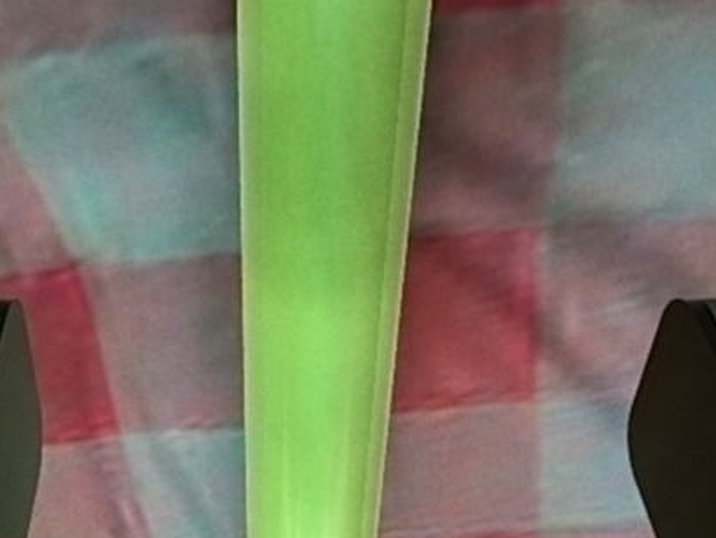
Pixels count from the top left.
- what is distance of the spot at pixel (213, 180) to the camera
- approx. 12.6 centimetres
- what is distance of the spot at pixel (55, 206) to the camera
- approx. 12.6 centimetres
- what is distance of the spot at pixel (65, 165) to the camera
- approx. 12.2 centimetres
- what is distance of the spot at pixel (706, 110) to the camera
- approx. 12.5 centimetres
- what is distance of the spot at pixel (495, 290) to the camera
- approx. 14.1 centimetres
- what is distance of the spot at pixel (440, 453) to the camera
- approx. 16.1 centimetres
